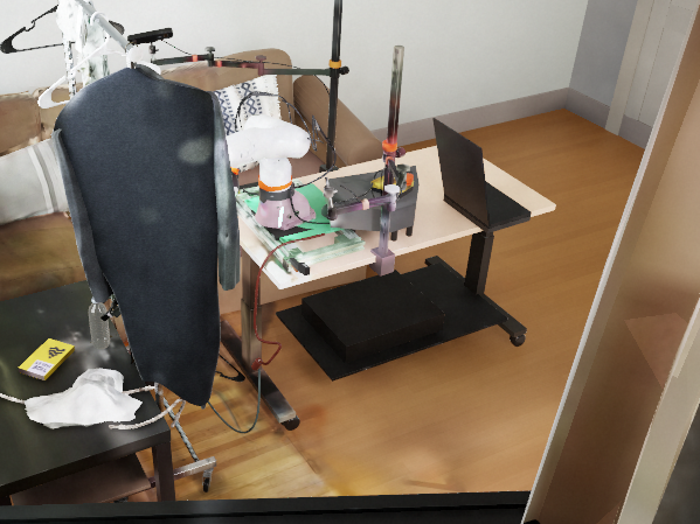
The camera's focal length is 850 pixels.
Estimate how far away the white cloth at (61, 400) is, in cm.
265.4
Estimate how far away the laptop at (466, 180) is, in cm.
314.0
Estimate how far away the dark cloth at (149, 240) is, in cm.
242.5
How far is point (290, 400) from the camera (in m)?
3.41
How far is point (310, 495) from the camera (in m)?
3.01
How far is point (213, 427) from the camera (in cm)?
328.5
